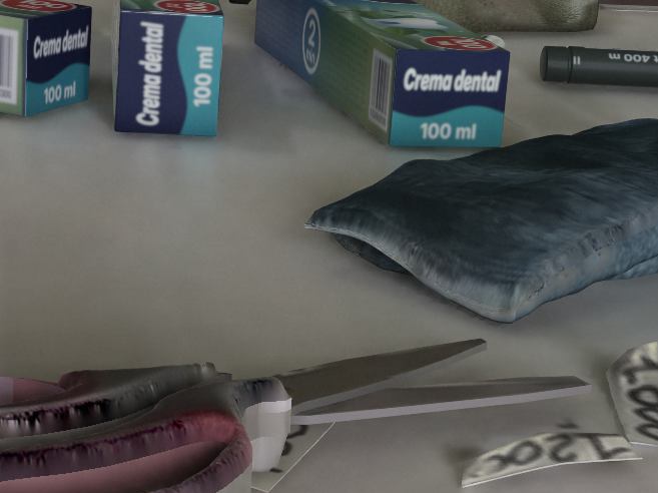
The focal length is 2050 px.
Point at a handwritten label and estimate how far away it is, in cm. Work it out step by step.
Location: (584, 447)
Edges: (463, 466), (625, 439)
Size in the image = √((625 - 463)² + (466 - 439)²) = 164 px
Actual size ≈ 3.3 cm
Depth = focal length · actual size / size in the image = 2050 · 3.3 / 164 = 41.2 cm
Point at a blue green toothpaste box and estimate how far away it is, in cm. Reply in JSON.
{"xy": [181, 43], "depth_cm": 65.3}
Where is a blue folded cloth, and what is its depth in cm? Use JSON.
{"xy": [524, 251], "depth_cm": 49.7}
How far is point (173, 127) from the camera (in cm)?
66.0
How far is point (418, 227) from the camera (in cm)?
50.9
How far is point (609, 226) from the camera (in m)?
0.504
